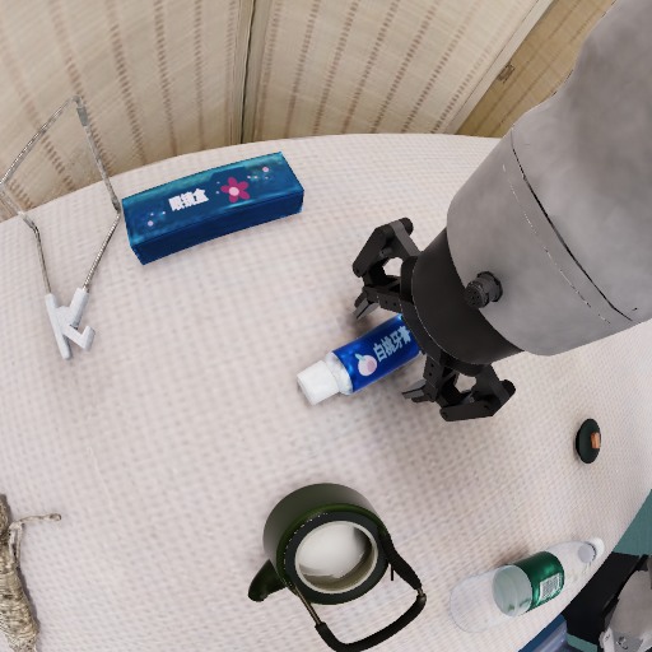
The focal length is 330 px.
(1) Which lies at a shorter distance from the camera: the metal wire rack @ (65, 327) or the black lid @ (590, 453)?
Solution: The metal wire rack is closer to the camera.
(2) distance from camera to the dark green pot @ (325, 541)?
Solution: The depth is 9.2 in.
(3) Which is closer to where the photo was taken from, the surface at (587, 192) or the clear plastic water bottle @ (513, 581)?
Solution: That would be the surface at (587, 192).
